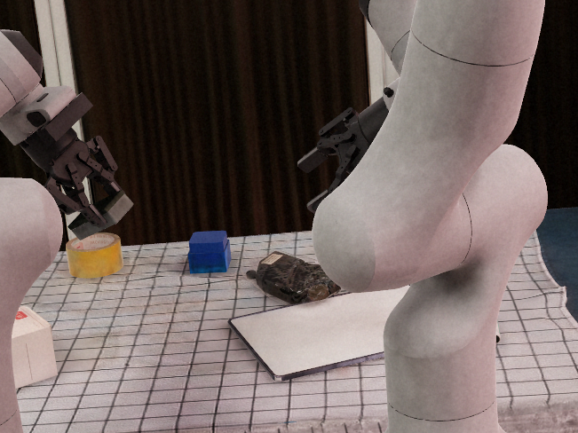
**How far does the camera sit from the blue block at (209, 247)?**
approx. 6.7 ft

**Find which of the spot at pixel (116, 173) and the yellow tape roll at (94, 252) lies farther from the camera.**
the spot at pixel (116, 173)

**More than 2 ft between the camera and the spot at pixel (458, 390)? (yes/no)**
yes

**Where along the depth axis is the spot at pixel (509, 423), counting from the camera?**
approx. 5.1 ft

